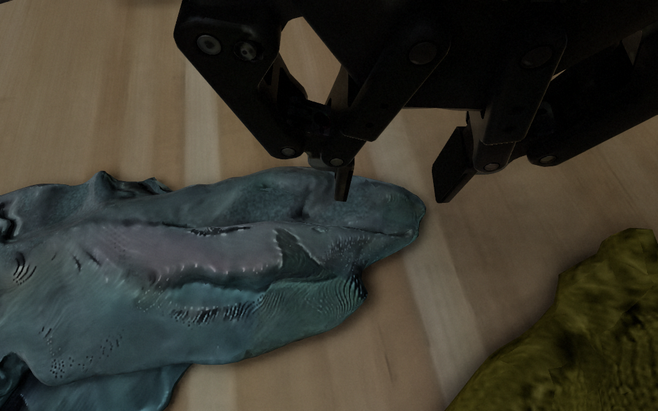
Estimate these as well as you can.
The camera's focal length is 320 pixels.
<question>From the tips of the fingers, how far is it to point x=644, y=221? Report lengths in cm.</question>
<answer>13.8 cm in a straight line.</answer>
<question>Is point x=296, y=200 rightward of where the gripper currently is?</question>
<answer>no</answer>
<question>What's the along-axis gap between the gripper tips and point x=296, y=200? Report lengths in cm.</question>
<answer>3.3 cm along the approach axis.</answer>
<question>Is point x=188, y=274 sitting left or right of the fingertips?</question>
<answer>Should be left.</answer>
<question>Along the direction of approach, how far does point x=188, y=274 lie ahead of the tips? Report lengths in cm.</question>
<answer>Roughly 3.4 cm.</answer>
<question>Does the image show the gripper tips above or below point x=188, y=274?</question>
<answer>In the image, the gripper tips are above point x=188, y=274.</answer>
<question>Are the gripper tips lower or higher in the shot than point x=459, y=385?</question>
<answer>In the shot, the gripper tips appear higher than point x=459, y=385.</answer>
